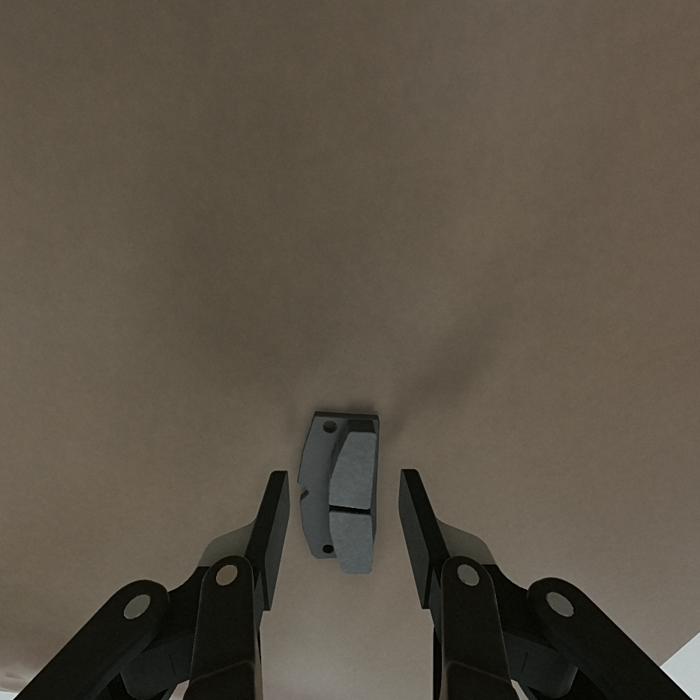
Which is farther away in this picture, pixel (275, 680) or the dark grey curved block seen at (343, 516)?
Pixel (275, 680)
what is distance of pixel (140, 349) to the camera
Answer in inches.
About 5.1 inches
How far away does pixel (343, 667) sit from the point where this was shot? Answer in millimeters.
About 195 millimeters
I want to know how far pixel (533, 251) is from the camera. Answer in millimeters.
About 125 millimeters
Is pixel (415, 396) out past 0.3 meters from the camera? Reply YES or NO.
NO
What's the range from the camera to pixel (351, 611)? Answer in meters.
About 0.181 meters
